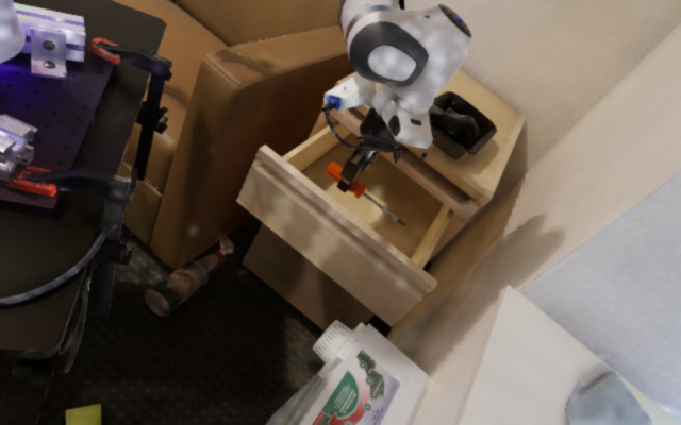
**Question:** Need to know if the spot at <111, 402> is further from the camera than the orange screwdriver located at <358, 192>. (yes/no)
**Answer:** yes

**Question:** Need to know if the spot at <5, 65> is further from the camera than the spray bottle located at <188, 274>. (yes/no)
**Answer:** no

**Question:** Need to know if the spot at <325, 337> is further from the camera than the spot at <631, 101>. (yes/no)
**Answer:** no

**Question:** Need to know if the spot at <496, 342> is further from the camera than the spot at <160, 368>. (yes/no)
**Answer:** no

